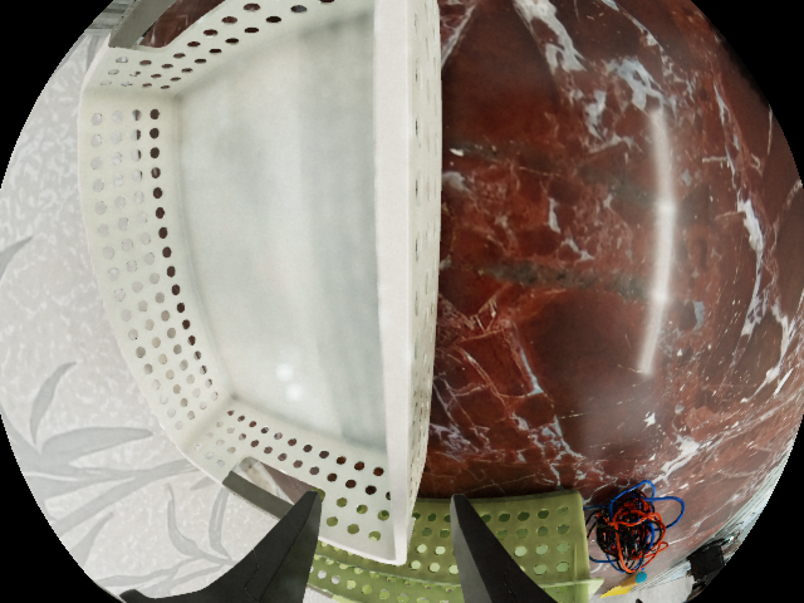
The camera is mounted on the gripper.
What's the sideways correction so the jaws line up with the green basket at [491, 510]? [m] About 0.076 m right, I think.
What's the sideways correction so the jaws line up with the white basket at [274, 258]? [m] About 0.067 m left, I think.
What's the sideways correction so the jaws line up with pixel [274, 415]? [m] About 0.104 m left, I think.
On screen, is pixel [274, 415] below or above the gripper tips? Pixel [274, 415] appears above the gripper tips in the picture.
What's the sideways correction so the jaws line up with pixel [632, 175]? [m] About 0.104 m right, I think.
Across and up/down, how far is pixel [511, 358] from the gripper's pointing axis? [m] The gripper should go 0.063 m right and 0.030 m up.
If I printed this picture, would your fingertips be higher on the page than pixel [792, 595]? Yes.
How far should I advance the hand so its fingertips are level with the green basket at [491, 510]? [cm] 5.6 cm along the approach axis.
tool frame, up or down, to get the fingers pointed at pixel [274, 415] In the tool frame, the vertical direction toward pixel [274, 415] is down.
